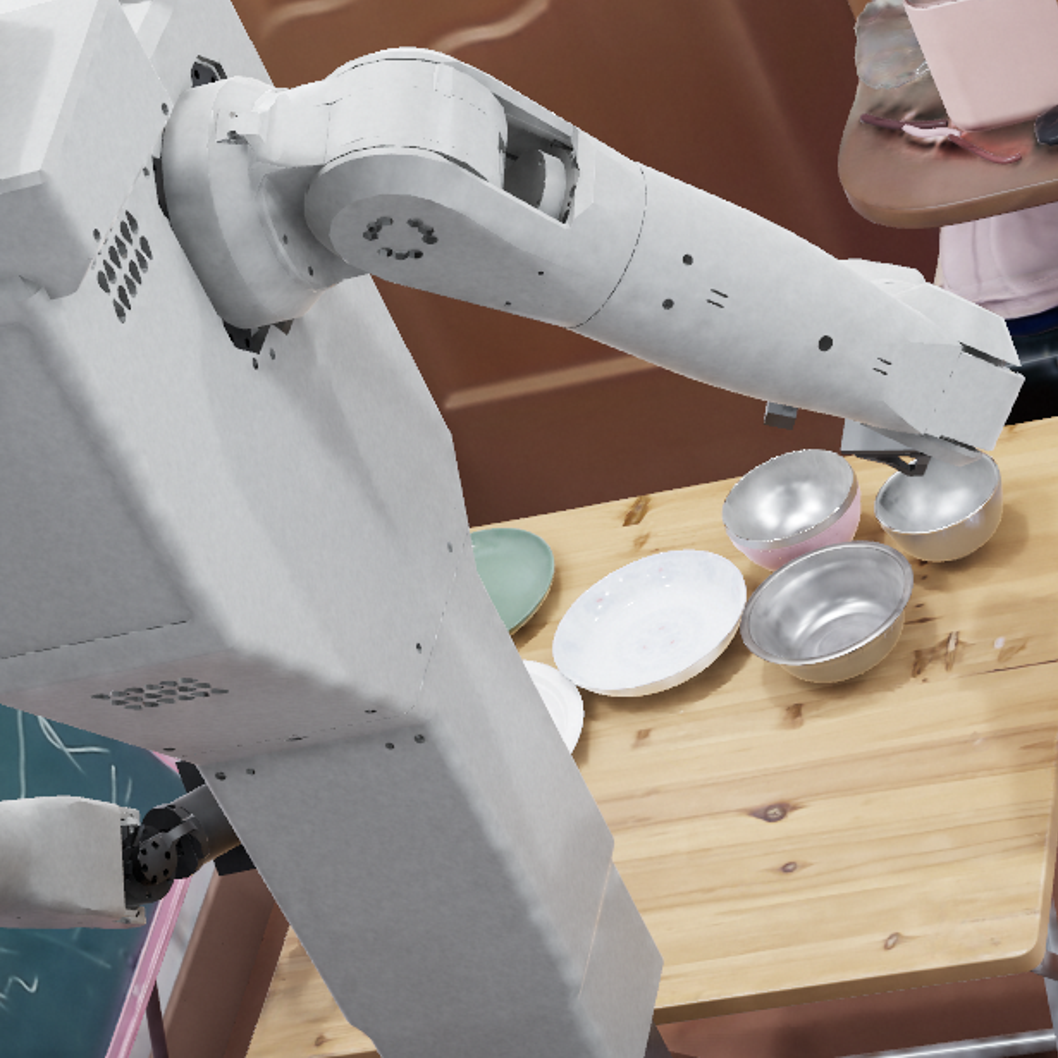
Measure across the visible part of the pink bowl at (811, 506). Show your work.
Real size ≈ 12.4 cm
Opposite edges: (726, 532), (858, 481)
Size in the image = sqrt((858 - 726)^2 + (532 - 481)^2) = 142 px
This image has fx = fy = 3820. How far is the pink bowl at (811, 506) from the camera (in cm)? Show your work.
Distance from the camera = focal length * real size / size in the image = 3820 * 12.4 / 142 = 333.6 cm
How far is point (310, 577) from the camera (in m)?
2.396
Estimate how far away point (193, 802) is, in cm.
309.3
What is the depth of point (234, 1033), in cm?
426.1
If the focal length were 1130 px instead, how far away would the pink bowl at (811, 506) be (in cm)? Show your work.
Distance from the camera = focal length * real size / size in the image = 1130 * 12.4 / 142 = 98.7 cm
